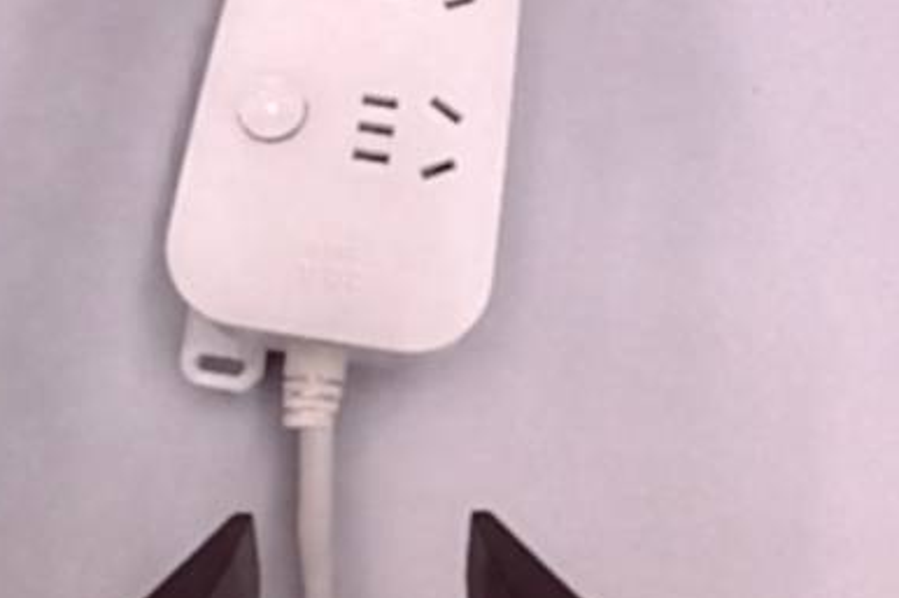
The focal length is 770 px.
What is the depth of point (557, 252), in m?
0.188
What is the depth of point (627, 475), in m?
0.176
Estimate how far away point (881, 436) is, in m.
0.180
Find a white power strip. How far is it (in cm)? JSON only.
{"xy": [404, 40], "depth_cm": 16.6}
